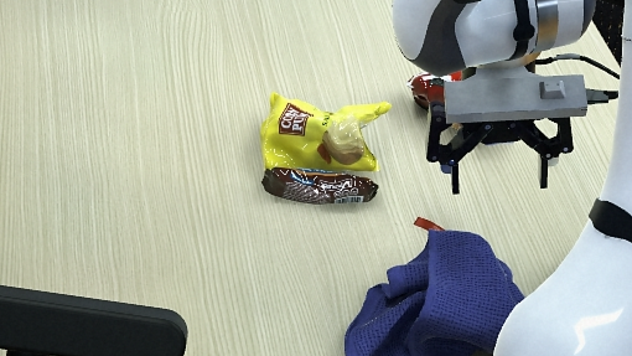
At what distance from the camera does the brown snack packet at x=302, y=179 appear?

1.57 m

Q: distance between the brown snack packet at x=302, y=179 and the purple-blue cloth at x=426, y=294?

0.28 m

How far away does pixel x=184, y=134 sit from the point where this was shot?

1.63 m

Judging from the image, how far is pixel x=3, y=56 from the yellow snack bag at x=294, y=135?

0.37 m

Range to the purple-blue cloth at x=426, y=294?

1.34 m

Along the viewing direction, how far away is the yellow snack bag at x=294, y=135?

1.58 m

Could you estimate how far pixel x=317, y=262 is from the camera?

1.49 m

